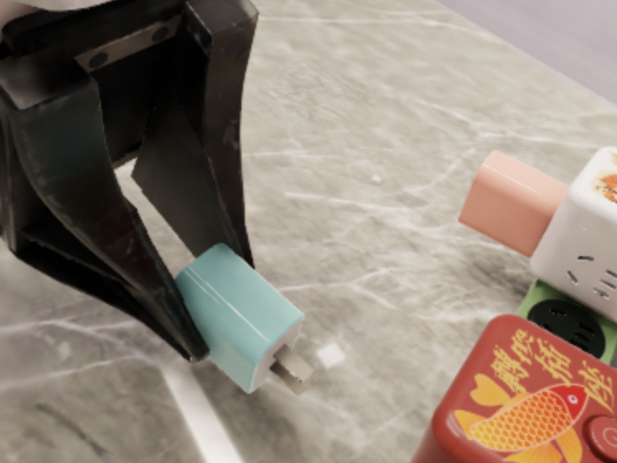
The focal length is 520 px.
Prompt: Need depth of the light blue plug seen at (245, 328) from the camera. (Unit: m) A rough figure will do. Digits only.
Response: 0.18

Prompt: Need depth of the red cube plug seen at (574, 457) from the camera. (Unit: m) A rough figure will do. Digits only.
Response: 0.14

Prompt: Need depth of the surface at (70, 195) from the camera. (Unit: m) A rough figure will do. Digits only.
Response: 0.14

